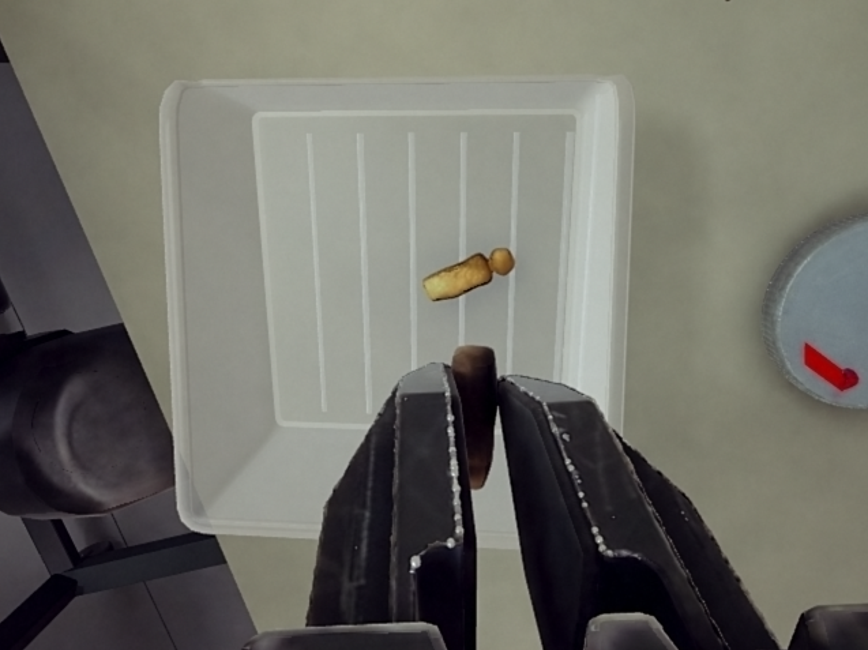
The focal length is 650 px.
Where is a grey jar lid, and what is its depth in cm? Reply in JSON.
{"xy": [842, 315], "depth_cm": 16.5}
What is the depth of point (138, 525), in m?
1.144
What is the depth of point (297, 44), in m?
0.167
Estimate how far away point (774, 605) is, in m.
0.201
